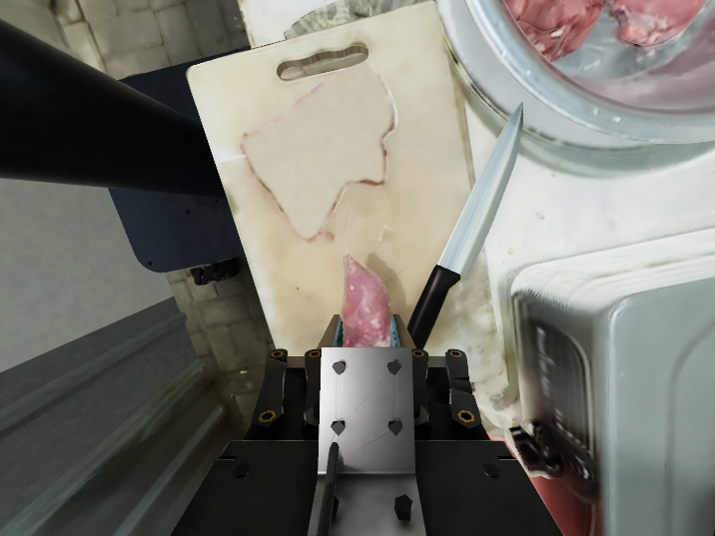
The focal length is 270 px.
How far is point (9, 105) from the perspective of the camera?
25.2 centimetres

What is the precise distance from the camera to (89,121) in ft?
1.048

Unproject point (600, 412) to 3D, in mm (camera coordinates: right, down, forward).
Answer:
(153, 91, 162)

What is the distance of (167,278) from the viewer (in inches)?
41.94

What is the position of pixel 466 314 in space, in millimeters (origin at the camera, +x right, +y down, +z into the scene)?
(109, 47, 262)

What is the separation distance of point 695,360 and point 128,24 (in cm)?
144.6

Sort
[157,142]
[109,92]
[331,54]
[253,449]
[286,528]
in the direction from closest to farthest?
[286,528], [253,449], [331,54], [109,92], [157,142]

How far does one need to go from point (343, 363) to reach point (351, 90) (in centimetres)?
22.9

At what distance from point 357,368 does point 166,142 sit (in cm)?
51.6

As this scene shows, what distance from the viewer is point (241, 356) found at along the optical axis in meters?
1.123

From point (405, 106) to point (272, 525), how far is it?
0.862 feet

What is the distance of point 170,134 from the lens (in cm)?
44.4

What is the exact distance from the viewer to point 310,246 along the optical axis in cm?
25.4

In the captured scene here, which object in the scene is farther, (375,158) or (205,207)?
(205,207)

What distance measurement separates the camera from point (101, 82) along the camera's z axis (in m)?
0.345

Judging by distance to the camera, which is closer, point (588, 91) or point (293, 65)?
point (588, 91)

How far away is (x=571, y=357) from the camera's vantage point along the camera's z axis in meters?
0.166
